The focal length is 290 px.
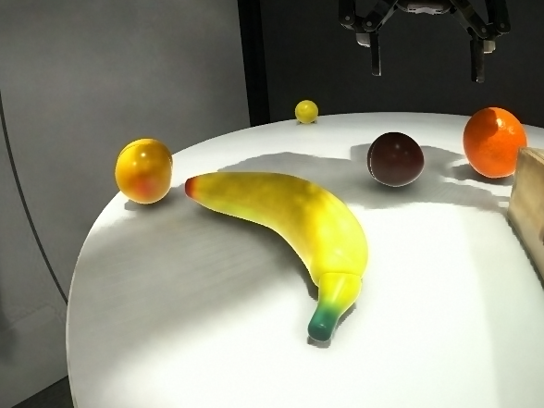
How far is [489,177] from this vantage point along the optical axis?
240 millimetres

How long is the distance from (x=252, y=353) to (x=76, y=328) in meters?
0.089

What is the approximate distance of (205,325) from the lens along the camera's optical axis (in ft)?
0.390

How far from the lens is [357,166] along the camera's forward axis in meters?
0.314

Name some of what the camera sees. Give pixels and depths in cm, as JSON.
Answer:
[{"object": "small yellow fruit", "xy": [302, 112], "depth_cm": 62.4}, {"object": "plum", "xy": [394, 150], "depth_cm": 22.1}, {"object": "orange fruit", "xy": [493, 131], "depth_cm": 21.2}, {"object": "yellow banana", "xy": [328, 253], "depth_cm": 11.6}]

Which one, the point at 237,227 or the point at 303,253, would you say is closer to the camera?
the point at 303,253

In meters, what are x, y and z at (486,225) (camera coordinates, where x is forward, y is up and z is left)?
(0.167, -0.016, -0.149)

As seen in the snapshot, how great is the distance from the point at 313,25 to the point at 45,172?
111.9cm

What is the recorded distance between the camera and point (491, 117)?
21.5 cm

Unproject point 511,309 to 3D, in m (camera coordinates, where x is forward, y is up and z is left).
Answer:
(0.097, -0.049, -0.109)

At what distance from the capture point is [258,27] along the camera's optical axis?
48.04 inches

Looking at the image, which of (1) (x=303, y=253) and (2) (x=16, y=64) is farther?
(2) (x=16, y=64)

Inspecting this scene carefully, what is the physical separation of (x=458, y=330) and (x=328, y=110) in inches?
46.09

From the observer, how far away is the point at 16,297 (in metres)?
0.631

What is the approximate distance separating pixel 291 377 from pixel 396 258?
91 mm

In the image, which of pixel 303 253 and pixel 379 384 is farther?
pixel 303 253

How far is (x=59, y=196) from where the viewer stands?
72.5 centimetres

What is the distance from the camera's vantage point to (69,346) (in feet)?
0.336
